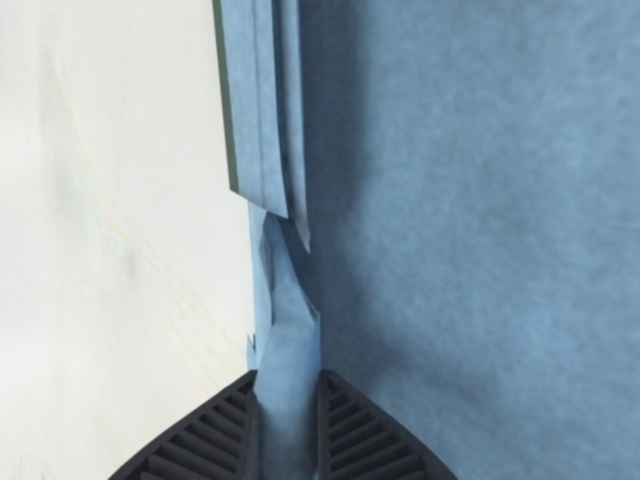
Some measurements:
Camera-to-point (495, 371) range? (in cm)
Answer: 14.9
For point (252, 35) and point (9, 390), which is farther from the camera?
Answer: point (9, 390)
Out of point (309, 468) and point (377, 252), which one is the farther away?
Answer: point (377, 252)
